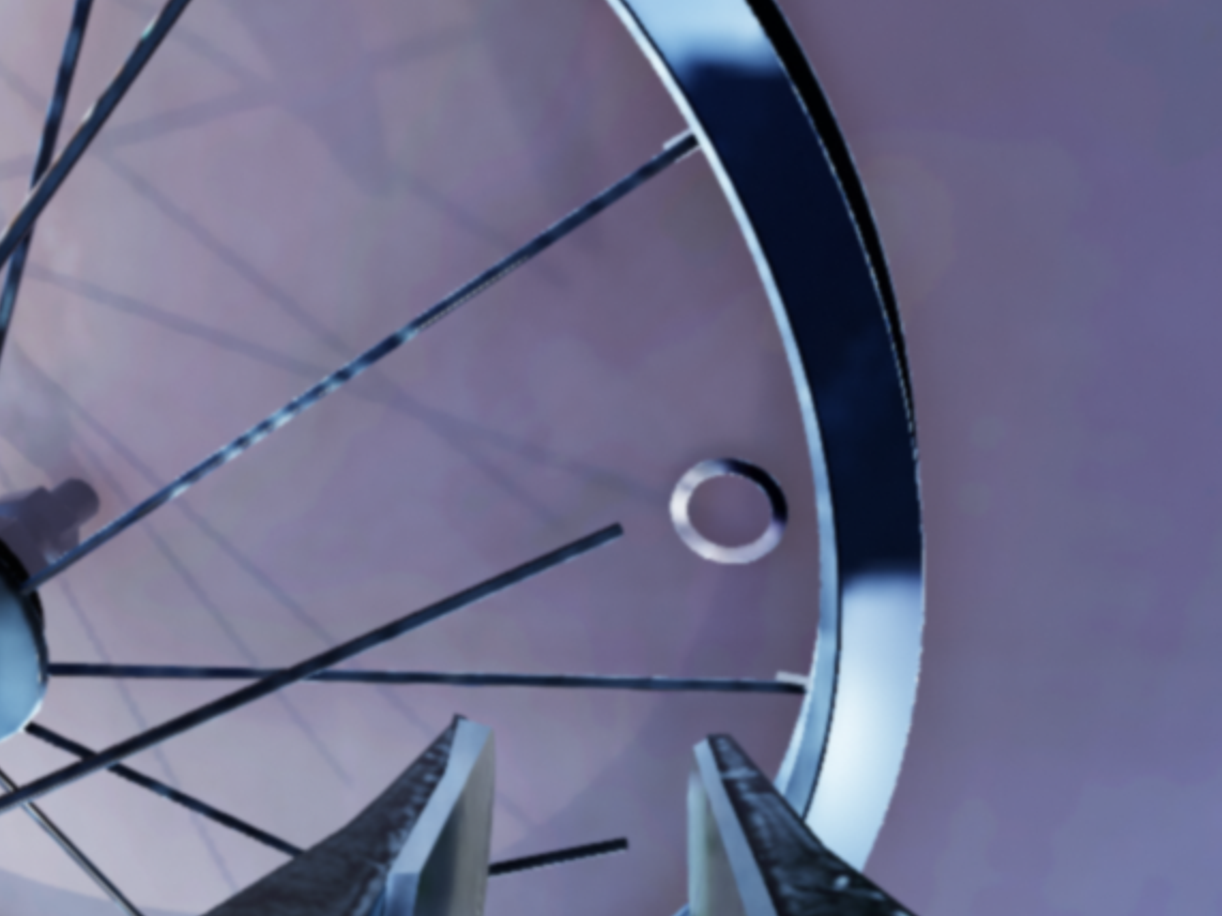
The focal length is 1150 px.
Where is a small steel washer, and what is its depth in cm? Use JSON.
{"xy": [735, 465], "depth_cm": 17.4}
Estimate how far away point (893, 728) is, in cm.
15.8
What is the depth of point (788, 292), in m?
0.135
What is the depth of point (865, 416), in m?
0.139
